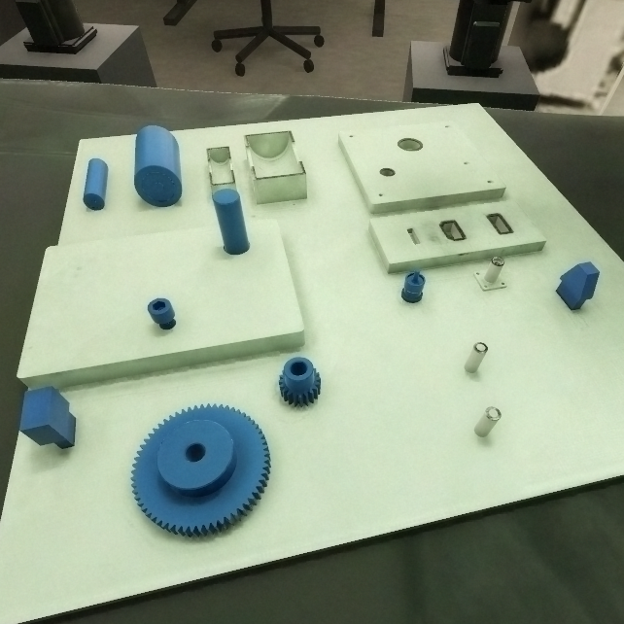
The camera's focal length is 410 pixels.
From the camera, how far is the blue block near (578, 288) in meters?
0.247
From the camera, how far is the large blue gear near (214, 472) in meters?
0.172
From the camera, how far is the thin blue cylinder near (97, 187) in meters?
0.336
